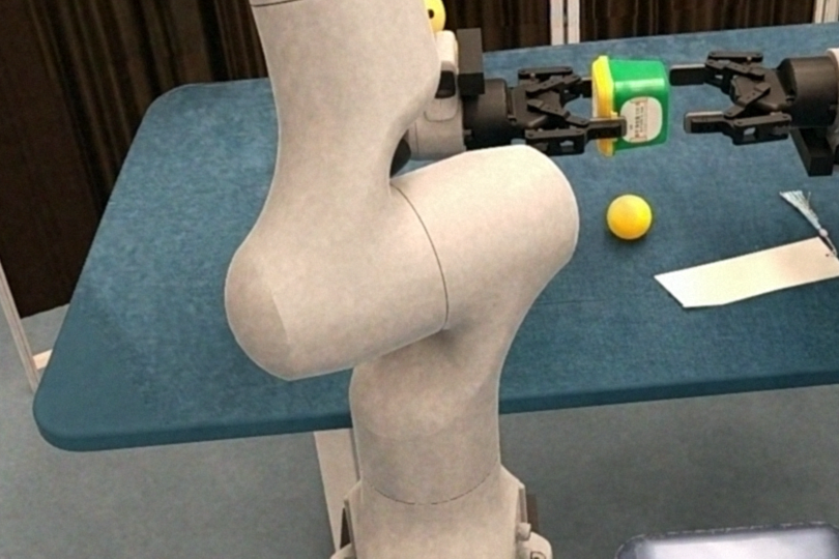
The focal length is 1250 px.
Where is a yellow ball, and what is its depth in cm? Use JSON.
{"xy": [626, 225], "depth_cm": 141.0}
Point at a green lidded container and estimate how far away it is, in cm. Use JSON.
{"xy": [637, 81], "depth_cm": 126.7}
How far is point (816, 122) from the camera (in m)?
1.296
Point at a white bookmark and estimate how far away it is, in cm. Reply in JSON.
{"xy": [735, 277], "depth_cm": 137.6}
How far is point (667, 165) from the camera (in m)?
1.560
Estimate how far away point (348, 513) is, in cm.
102.2
